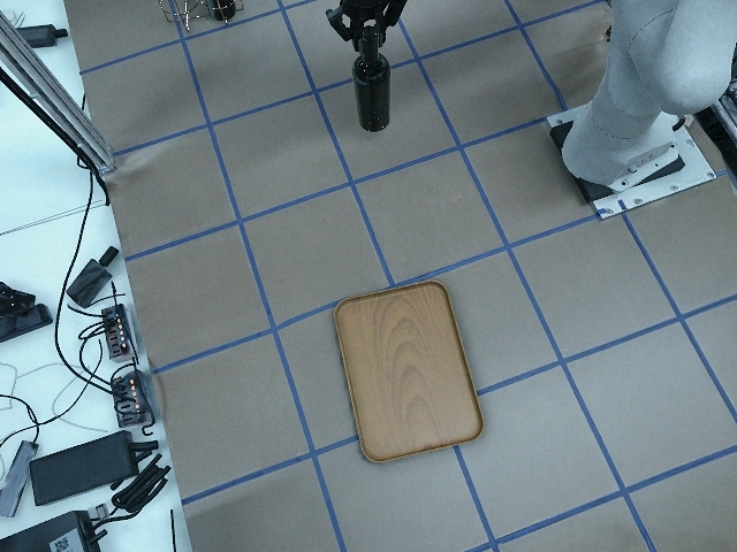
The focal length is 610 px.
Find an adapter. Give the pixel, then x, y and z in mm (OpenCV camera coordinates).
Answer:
(99, 275), at (-555, -1, 1269)

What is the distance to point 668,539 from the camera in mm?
1011

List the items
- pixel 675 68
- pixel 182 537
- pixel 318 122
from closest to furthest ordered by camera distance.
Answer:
pixel 675 68 → pixel 182 537 → pixel 318 122

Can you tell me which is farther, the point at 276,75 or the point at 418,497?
the point at 276,75

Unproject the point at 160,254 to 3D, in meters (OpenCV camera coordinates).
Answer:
(-0.414, -0.042, 1.225)

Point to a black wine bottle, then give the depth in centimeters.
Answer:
[375,82], 110.1 centimeters

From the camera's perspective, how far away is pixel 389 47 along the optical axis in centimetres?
137.4

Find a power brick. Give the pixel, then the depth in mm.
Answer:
[68, 481], 1131 mm

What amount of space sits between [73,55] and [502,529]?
1.44 metres

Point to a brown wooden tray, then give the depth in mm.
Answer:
(410,386), 1111 mm

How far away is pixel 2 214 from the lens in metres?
1.36

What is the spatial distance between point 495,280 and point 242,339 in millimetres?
495

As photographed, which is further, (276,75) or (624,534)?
(276,75)

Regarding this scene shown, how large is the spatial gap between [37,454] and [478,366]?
85.9cm

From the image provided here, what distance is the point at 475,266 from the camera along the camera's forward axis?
3.899 ft

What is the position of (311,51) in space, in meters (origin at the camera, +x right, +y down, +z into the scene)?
(-0.128, -0.505, 1.380)

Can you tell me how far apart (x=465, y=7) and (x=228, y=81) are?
0.56m

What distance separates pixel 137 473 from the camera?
3.775 ft

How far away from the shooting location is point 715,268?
1.17m

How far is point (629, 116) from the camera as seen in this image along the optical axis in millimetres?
1014

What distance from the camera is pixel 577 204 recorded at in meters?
1.22
